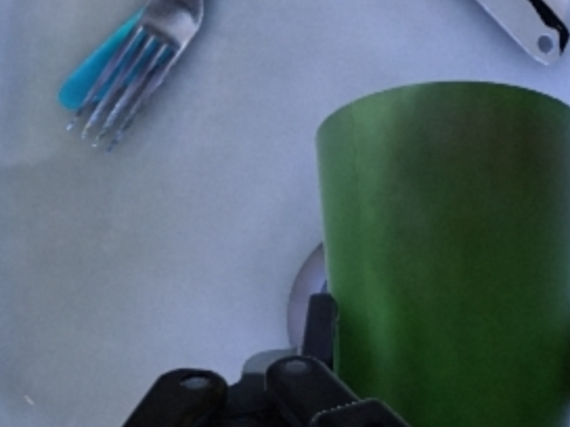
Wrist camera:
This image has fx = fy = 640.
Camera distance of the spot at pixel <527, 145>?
13.5 cm.
